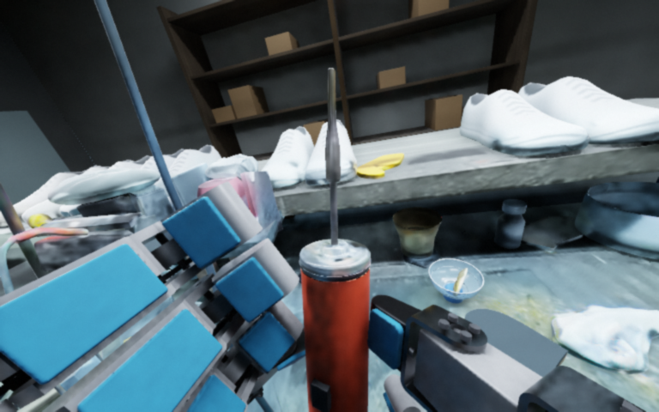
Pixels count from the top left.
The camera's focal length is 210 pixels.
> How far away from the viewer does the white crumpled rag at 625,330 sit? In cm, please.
26.3 centimeters
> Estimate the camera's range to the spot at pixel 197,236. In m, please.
0.080 meters
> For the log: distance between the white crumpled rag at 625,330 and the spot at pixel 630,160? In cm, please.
22.3 centimeters
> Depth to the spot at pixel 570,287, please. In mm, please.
335 millimeters
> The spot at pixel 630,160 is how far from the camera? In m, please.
0.292 meters
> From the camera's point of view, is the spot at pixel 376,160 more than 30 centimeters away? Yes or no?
Yes
